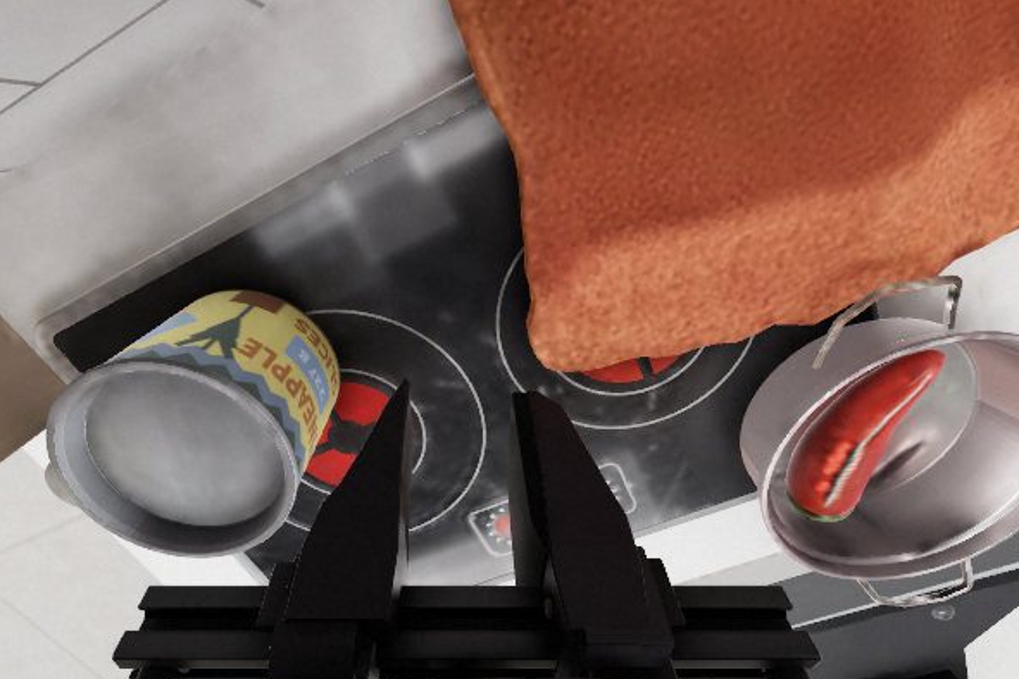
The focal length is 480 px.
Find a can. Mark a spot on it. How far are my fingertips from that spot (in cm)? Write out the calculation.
Where the fingertips would meet: pixel (464, 435), depth ≈ 10.9 cm
Can: pixel (233, 469), depth ≈ 13.6 cm
Ahead = object depth − fingertip depth = 13.6 − 10.9 = 2.7 cm
Right of the fingertips ≈ -6.5 cm
Down from the fingertips ≈ 1.6 cm
Total distance = √(ahead² + right² + down²) = √(2.7² + (-6.5)² + 1.6²) = 7.2 cm
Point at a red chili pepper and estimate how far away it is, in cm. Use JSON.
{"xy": [857, 443], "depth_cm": 14.7}
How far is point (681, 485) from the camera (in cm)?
19.5
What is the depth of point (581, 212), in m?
0.143
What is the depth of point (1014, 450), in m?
0.164
